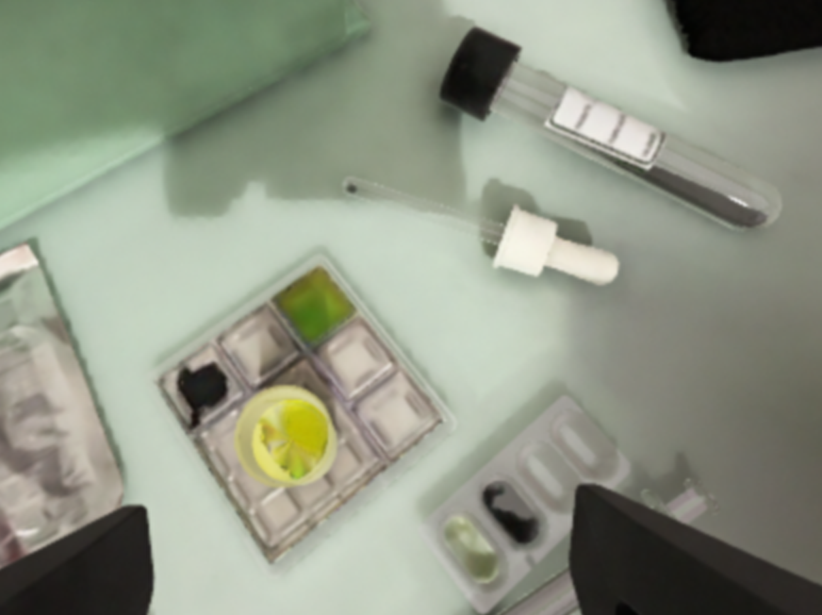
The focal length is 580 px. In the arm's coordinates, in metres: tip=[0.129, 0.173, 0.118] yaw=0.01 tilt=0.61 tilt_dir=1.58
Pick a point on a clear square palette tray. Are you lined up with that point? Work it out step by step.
Clear square palette tray: pixel (309, 311)
Where the gripper would land if it went straight down: (363, 506)
Offset right in the picture ≈ -0.019 m
Offset up in the picture ≈ 0.064 m
Picture right, in the arm's axes = (cos(yaw), sin(yaw)) = (cos(0.01), sin(0.01)) = (1.000, 0.010)
Picture up, in the arm's axes = (-sin(yaw), cos(yaw)) = (-0.010, 1.000)
Move = offset right × picture right + offset up × picture up = -0.019 × (1.000, 0.010) + 0.064 × (-0.010, 1.000) = (-0.020, 0.064) m
Target = tip + move = (0.129, 0.173) + (-0.020, 0.064) = (0.109, 0.237) m
Distance to move = √((-0.020)² + 0.064²) = 0.067 m
Lined up (within 0.02 m)? 0.067 ≥ 0.02, so no
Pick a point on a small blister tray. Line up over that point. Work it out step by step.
Small blister tray: pixel (520, 501)
Where the gripper would land if it went straight down: (363, 506)
Offset right in the picture ≈ 0.050 m
Offset up in the picture ≈ 0.001 m
Picture right, in the arm's axes = (cos(yaw), sin(yaw)) = (cos(0.01), sin(0.01)) = (1.000, 0.010)
Picture up, in the arm's axes = (-sin(yaw), cos(yaw)) = (-0.010, 1.000)
Move = offset right × picture right + offset up × picture up = 0.050 × (1.000, 0.010) + 0.001 × (-0.010, 1.000) = (0.050, 0.002) m
Target = tip + move = (0.129, 0.173) + (0.050, 0.002) = (0.179, 0.175) m
Distance to move = √(0.050² + 0.002²) = 0.050 m
Lined up to begin with (within 0.02 m)? 0.050 ≥ 0.02, so no
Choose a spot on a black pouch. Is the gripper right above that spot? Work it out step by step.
Black pouch: pixel (754, 1)
Where the gripper would land if it went straight down: (363, 506)
Offset right in the picture ≈ 0.164 m
Offset up in the picture ≈ 0.195 m
Picture right, in the arm's axes = (cos(yaw), sin(yaw)) = (cos(0.01), sin(0.01)) = (1.000, 0.010)
Picture up, in the arm's axes = (-sin(yaw), cos(yaw)) = (-0.010, 1.000)
Move = offset right × picture right + offset up × picture up = 0.164 × (1.000, 0.010) + 0.195 × (-0.010, 1.000) = (0.162, 0.197) m
Target = tip + move = (0.129, 0.173) + (0.162, 0.197) = (0.291, 0.370) m
Distance to move = √(0.162² + 0.197²) = 0.255 m
Lined up (within 0.02 m)? 0.255 ≥ 0.02, so no
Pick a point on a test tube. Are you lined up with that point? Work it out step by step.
Test tube: pixel (527, 96)
Where the gripper would land if it went straight down: (363, 506)
Offset right in the picture ≈ 0.061 m
Offset up in the picture ≈ 0.142 m
Picture right, in the arm's axes = (cos(yaw), sin(yaw)) = (cos(0.01), sin(0.01)) = (1.000, 0.010)
Picture up, in the arm's axes = (-sin(yaw), cos(yaw)) = (-0.010, 1.000)
Move = offset right × picture right + offset up × picture up = 0.061 × (1.000, 0.010) + 0.142 × (-0.010, 1.000) = (0.060, 0.143) m
Target = tip + move = (0.129, 0.173) + (0.060, 0.143) = (0.189, 0.316) m
Distance to move = √(0.060² + 0.143²) = 0.155 m
Lined up (within 0.02 m)? 0.155 ≥ 0.02, so no
